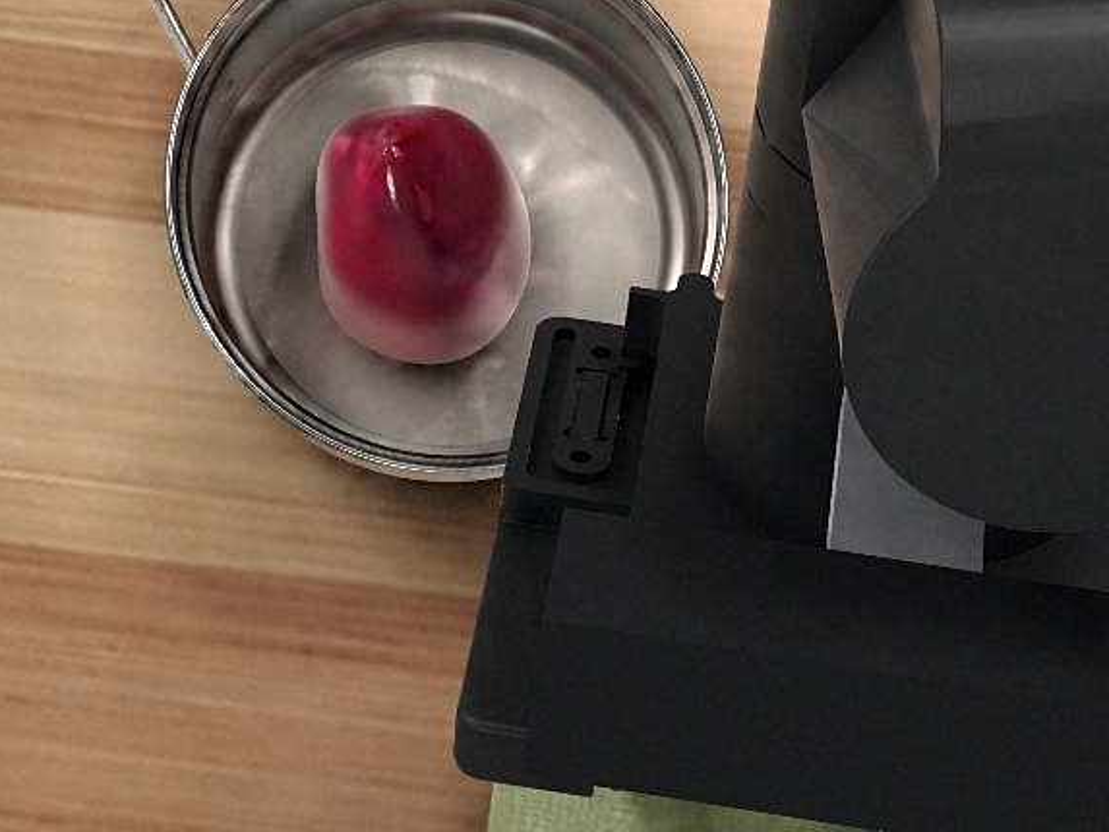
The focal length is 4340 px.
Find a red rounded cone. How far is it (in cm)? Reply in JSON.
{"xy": [455, 221], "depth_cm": 73.1}
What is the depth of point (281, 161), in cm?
77.3
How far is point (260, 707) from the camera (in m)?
0.749
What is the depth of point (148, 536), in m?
0.757
